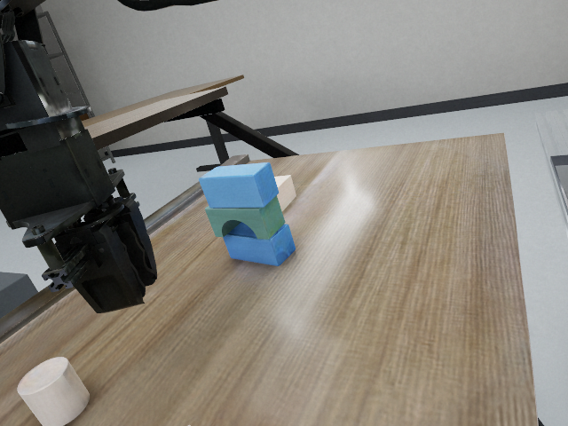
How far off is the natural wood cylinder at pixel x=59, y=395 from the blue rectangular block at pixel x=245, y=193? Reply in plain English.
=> Just about 18.2 centimeters.
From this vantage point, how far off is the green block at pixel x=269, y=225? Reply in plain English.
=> Looks like 33.5 centimeters.
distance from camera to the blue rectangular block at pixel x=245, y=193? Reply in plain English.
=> I'd say 32.1 centimeters.
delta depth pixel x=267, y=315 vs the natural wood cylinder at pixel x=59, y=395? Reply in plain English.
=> Roughly 5.1 centimeters farther from the camera.
